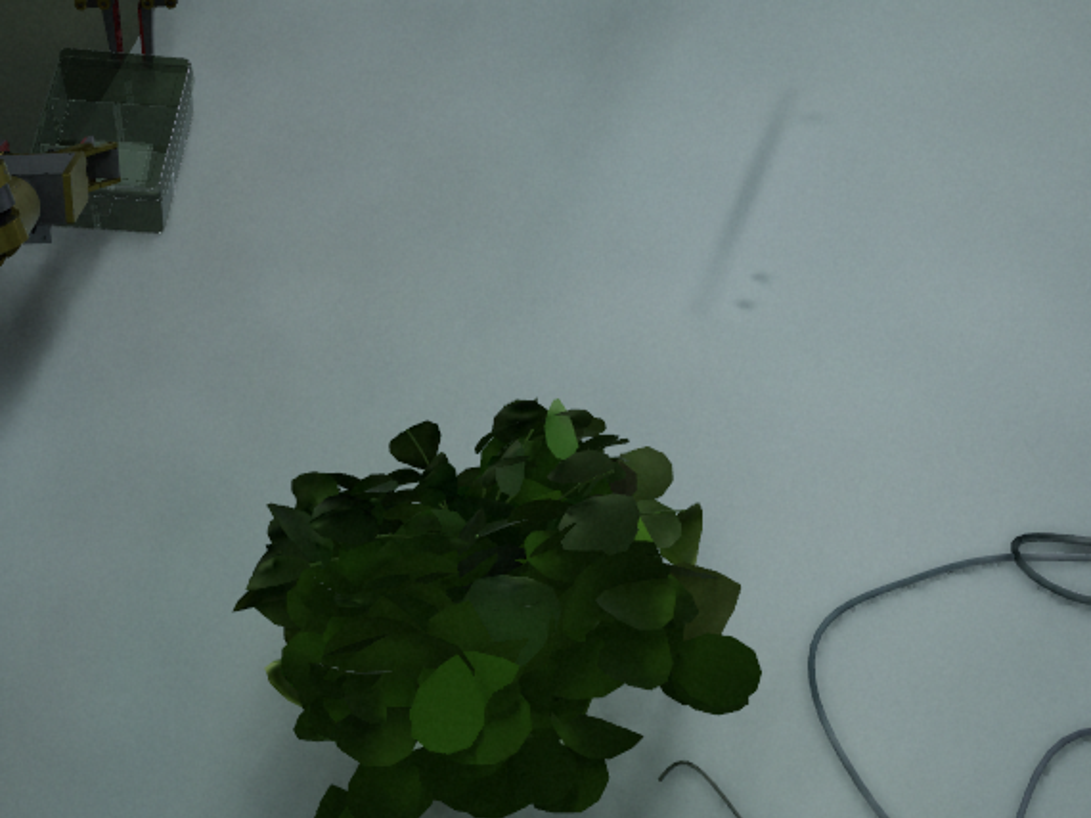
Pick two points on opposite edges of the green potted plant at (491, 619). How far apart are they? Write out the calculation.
True size ≈ 32.5 cm
Opposite edges: (280, 693), (698, 549)
Apparent size = √((698 − 280)² + (693 − 549)²) = 442 px
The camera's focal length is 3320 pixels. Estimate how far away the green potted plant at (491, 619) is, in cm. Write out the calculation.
Depth = focal length × true size ÷ apparent size = 3320 × 32.5 ÷ 442 = 244.1 cm
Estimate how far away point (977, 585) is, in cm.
258.4
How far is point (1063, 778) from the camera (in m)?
2.470
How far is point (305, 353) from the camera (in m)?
2.716
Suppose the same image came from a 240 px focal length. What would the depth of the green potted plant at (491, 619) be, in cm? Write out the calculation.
Depth = focal length × true size ÷ apparent size = 240 × 32.5 ÷ 442 = 17.6 cm
